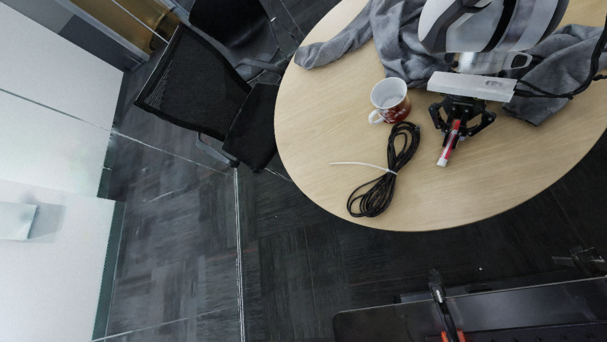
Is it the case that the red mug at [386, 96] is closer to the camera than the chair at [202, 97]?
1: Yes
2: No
1
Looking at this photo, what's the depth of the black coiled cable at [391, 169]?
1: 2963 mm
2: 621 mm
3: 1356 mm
2
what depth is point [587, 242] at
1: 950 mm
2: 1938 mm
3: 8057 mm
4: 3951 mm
1
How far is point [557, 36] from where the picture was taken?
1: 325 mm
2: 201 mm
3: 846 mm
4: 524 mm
4
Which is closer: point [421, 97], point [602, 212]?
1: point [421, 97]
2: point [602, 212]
1
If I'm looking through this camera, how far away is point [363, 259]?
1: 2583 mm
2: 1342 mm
2
